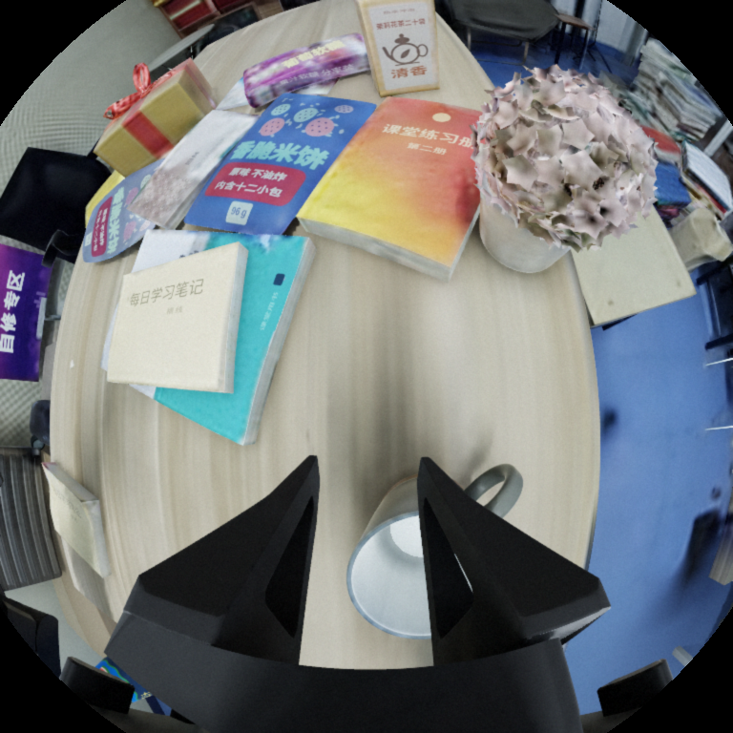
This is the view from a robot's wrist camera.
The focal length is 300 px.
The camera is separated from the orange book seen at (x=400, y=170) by 24.4 cm.
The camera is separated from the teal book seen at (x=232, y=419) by 23.9 cm.
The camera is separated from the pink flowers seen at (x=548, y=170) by 10.5 cm.
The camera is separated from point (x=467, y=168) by 22.9 cm.
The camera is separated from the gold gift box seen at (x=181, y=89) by 26.4 cm.
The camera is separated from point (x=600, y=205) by 10.8 cm.
